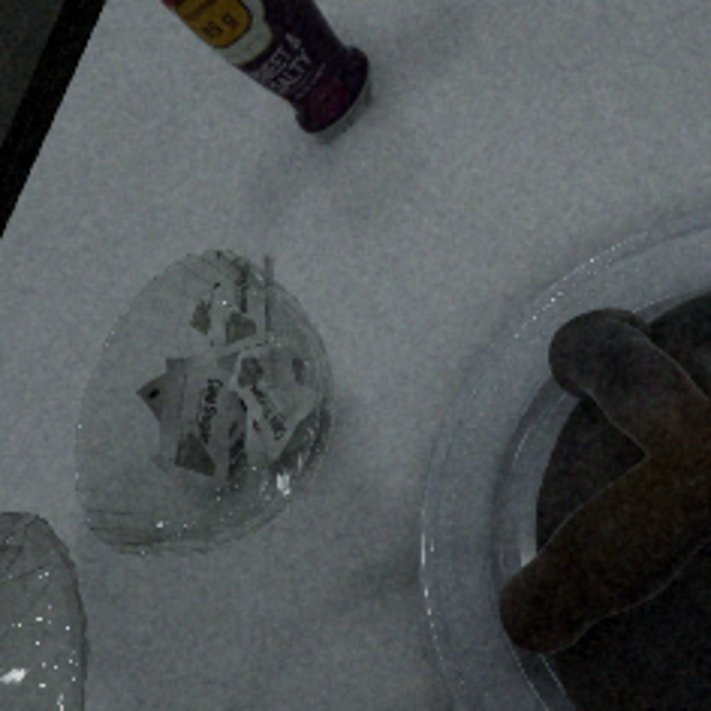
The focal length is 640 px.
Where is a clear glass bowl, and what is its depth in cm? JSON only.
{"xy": [233, 299], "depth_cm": 28.5}
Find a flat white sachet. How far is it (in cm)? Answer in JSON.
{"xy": [194, 453], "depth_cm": 29.1}
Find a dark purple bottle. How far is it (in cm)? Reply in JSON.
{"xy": [254, 13], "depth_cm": 26.5}
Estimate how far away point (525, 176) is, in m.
0.24
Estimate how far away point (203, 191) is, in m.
0.39
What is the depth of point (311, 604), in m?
0.25
